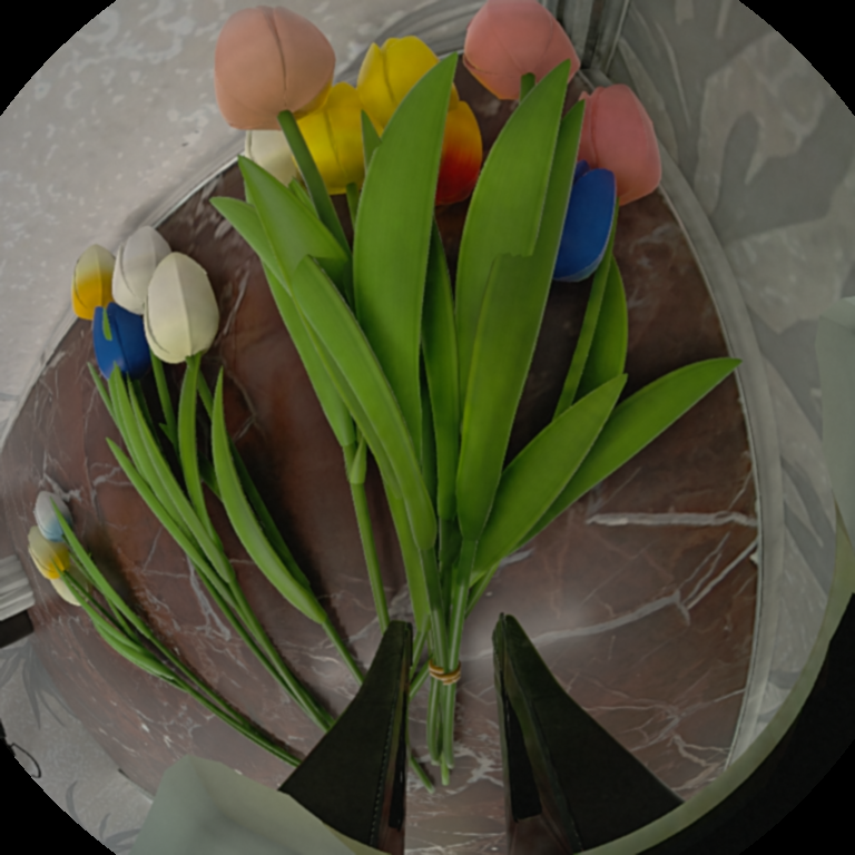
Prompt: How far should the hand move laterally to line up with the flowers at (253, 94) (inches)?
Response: My estimate is 1.9 in left.

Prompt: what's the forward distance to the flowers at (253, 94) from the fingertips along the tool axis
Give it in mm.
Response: I'd say 19 mm.

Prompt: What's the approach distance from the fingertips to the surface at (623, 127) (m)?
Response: 0.046 m along the approach axis.

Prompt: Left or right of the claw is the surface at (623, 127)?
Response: For the surface at (623, 127), it's right.

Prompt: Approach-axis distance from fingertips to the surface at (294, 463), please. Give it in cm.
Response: Roughly 5.8 cm ahead of the tips.

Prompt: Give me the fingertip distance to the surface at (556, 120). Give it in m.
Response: I estimate 0.135 m.

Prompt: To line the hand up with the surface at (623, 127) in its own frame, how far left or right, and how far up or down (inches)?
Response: Move the gripper 2.1 in right and 5.8 in up.

